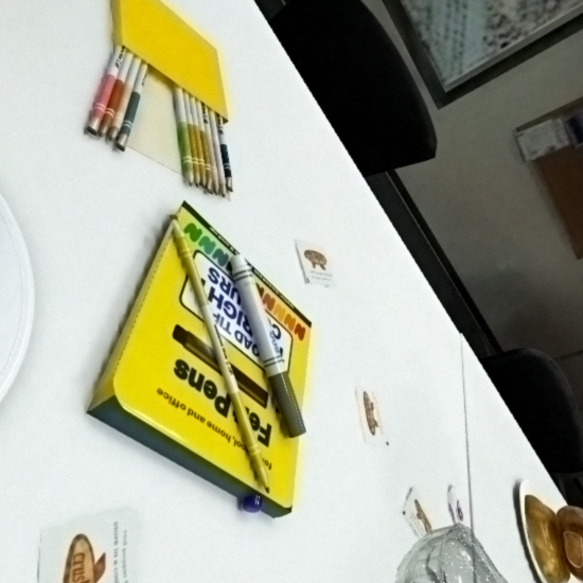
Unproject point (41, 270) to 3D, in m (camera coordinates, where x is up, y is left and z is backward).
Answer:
(0.012, 0.134, -0.284)

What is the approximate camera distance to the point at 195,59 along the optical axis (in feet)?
1.578

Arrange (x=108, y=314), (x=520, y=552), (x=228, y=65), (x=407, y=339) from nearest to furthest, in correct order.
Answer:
1. (x=108, y=314)
2. (x=228, y=65)
3. (x=407, y=339)
4. (x=520, y=552)

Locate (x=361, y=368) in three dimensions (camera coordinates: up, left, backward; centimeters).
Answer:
(-8.2, -7.7, -55.6)

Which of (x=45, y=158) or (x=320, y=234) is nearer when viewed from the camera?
(x=45, y=158)

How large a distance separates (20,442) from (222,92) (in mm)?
371

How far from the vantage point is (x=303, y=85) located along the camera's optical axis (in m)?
0.730

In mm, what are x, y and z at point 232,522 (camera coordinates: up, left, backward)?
(-144, 36, -331)

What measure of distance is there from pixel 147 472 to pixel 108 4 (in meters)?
0.363

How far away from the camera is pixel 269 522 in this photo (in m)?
0.358

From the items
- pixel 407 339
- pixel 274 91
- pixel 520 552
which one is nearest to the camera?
pixel 274 91

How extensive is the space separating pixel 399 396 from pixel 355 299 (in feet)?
0.412

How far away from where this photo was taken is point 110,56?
397 mm

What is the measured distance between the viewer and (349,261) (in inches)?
24.94

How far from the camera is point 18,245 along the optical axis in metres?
0.265

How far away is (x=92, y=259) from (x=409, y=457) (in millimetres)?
413

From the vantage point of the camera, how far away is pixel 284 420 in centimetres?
37.1

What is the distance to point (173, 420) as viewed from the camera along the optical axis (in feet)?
0.973

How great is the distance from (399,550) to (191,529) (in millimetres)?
260

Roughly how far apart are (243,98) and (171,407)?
37.9 cm

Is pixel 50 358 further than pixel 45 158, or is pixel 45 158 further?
pixel 45 158

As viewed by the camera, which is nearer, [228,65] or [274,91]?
[228,65]

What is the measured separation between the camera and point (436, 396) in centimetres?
71.0
